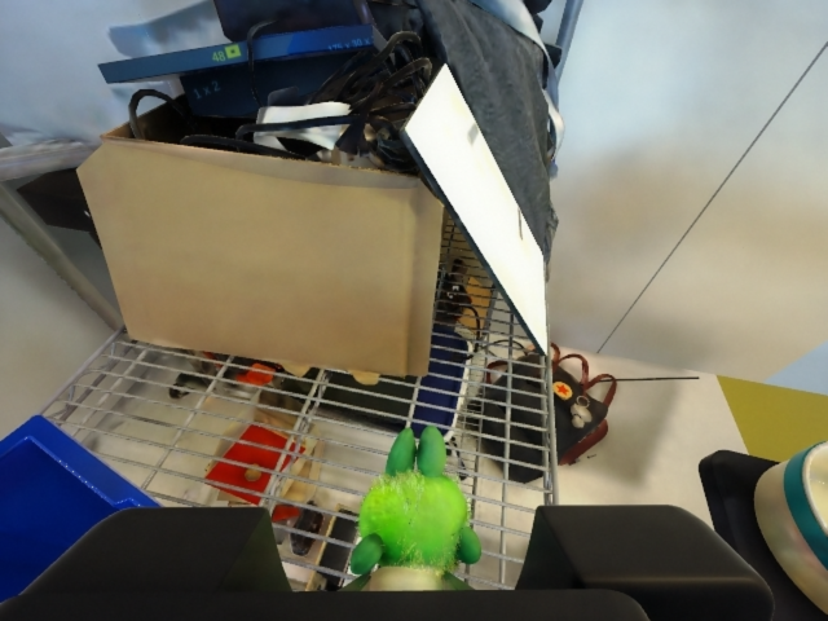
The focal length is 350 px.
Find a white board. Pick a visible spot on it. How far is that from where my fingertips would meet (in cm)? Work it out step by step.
Where the fingertips would meet: pixel (404, 582), depth: about 12.9 cm
White board: pixel (448, 167), depth: about 31.5 cm
Forward = object depth - fingertip depth = 31.5 - 12.9 = 18.6 cm
Right of the fingertips: about 3.4 cm
Down from the fingertips: about -23.0 cm
Total distance = sqrt(forward^2 + right^2 + down^2) = sqrt(18.6^2 + 3.4^2 + (-23.0)^2) = 29.8 cm
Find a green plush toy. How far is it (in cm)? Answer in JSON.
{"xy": [415, 519], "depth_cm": 12.3}
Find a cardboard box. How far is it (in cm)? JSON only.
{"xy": [189, 264], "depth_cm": 37.7}
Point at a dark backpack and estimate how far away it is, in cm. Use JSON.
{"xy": [568, 403], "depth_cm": 101.9}
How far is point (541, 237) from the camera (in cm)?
55.9
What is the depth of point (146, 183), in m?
0.348
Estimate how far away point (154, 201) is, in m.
0.354
